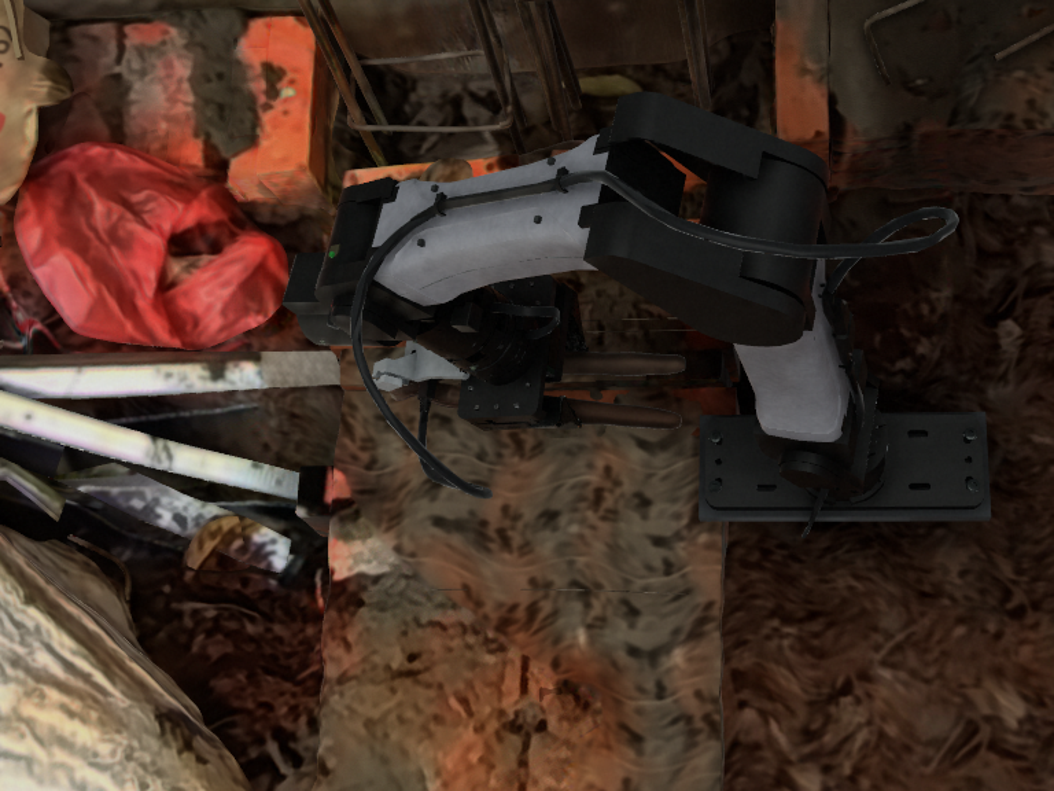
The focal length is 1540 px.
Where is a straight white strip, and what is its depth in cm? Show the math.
Pixel: (275, 371)
Opposite edges: (169, 351), (170, 395)
Size in the image = √((170 − 169)² + (395 − 351)²) = 44 px
Physical size ≈ 3.7 cm
Depth = focal length × physical size / size in the image = 1540 × 3.7 / 44 = 129.5 cm
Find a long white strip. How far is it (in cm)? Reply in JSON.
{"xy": [126, 449], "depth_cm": 125.9}
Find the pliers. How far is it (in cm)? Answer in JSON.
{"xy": [666, 365], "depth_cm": 112.4}
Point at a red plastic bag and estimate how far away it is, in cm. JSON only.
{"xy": [78, 205], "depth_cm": 130.8}
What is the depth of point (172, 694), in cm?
116.5
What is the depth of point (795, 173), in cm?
78.7
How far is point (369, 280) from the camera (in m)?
0.89
